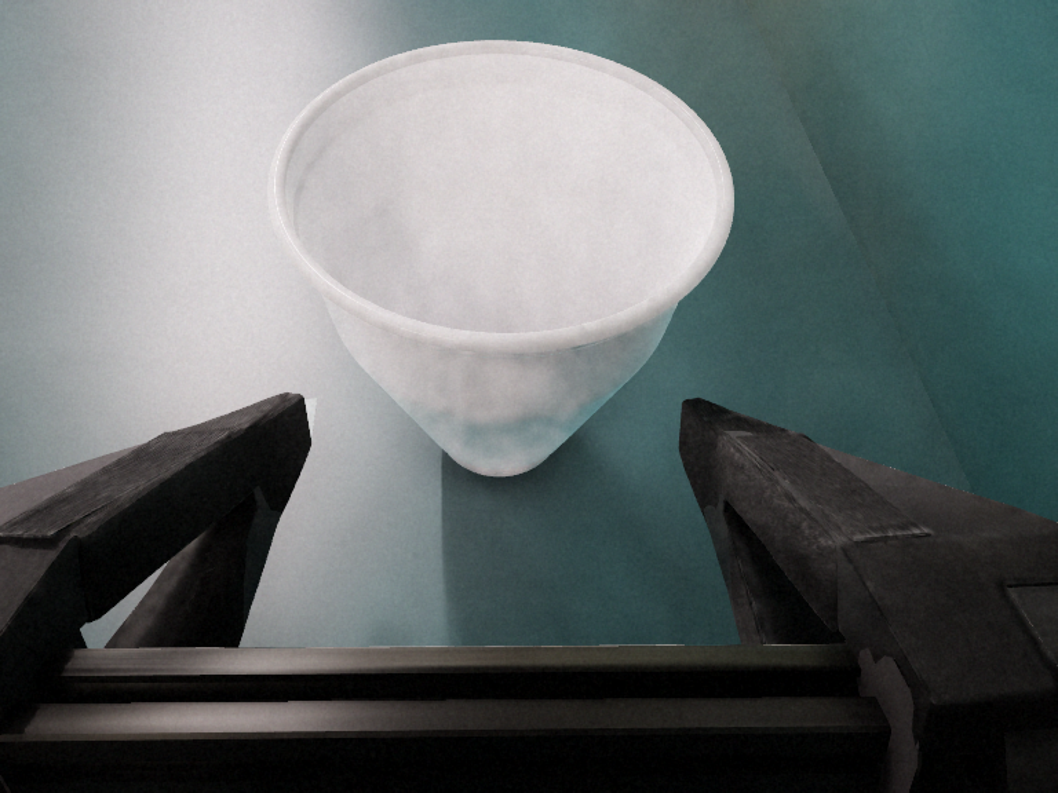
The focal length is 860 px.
What is the depth value of the white cup? Tell me briefly. About 7.8 inches.
What width must the gripper clear to close on the white cup? Tell me briefly. Roughly 3.1 inches.
